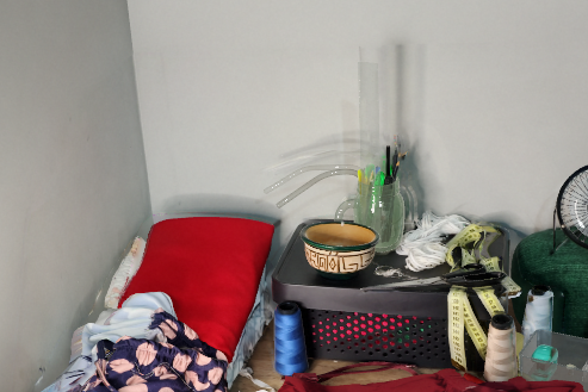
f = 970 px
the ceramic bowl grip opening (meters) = 0.11
